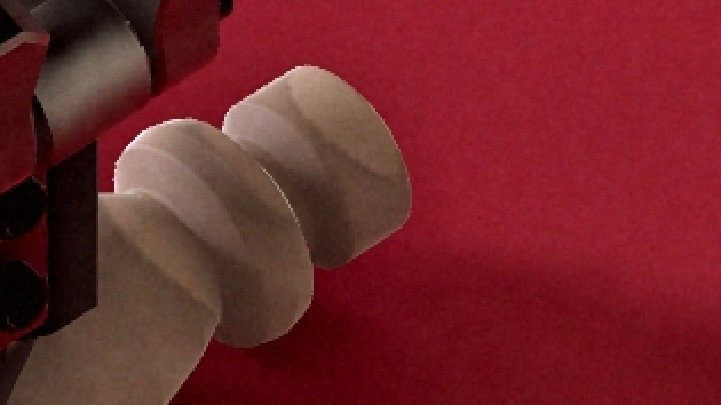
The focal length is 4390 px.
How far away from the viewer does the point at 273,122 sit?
15.17 inches

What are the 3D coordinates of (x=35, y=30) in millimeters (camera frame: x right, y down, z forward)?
(-21, -11, 291)

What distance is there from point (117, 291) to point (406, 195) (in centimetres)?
3.3

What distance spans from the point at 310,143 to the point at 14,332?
0.061 metres

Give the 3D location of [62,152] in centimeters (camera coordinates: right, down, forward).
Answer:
(-2.1, -0.3, 30.4)

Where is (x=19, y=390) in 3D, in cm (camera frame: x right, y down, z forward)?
(-2.8, 1.6, 36.4)

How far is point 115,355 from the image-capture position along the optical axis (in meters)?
0.367

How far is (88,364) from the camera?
1.200 ft

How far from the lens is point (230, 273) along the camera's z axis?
0.377 meters

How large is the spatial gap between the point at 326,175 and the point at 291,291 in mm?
11

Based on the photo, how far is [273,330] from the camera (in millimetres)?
381

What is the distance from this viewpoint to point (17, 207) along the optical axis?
0.319 m

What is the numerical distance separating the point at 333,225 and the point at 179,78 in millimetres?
77

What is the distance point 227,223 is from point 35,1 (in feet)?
0.226

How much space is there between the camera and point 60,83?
0.301 metres

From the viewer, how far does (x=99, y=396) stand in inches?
14.45

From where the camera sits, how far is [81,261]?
0.335m
